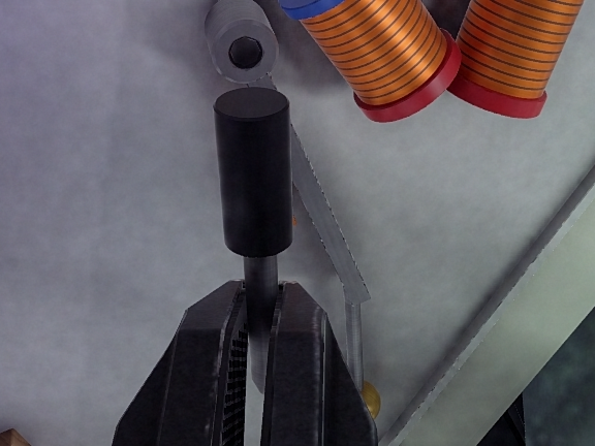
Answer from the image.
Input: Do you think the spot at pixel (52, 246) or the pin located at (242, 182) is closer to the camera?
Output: pin located at (242, 182)
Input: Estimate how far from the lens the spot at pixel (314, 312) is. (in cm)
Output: 13.7
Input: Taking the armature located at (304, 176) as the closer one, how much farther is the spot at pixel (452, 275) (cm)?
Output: 5.2
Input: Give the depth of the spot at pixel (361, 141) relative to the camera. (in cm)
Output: 23.6
